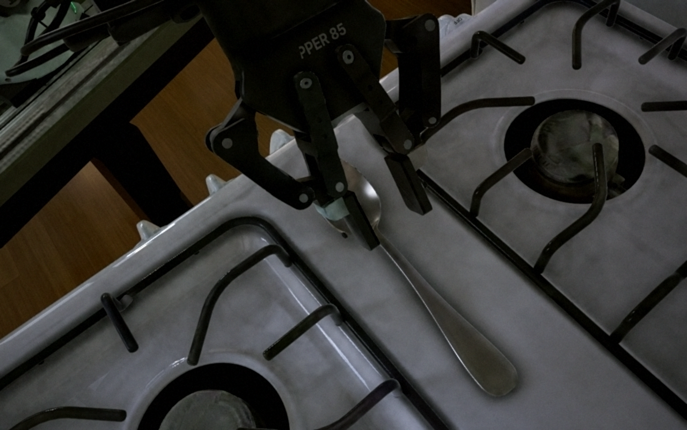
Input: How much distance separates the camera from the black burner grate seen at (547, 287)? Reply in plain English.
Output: Approximately 34.3 cm.
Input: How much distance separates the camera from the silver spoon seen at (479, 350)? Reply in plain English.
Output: Approximately 32.5 cm.
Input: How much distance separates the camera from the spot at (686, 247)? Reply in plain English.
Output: Approximately 37.1 cm.
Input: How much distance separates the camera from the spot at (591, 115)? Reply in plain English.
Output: Approximately 41.5 cm.
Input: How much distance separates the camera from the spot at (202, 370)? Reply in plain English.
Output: Approximately 42.9 cm.
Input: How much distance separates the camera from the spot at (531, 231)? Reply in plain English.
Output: Approximately 39.3 cm.
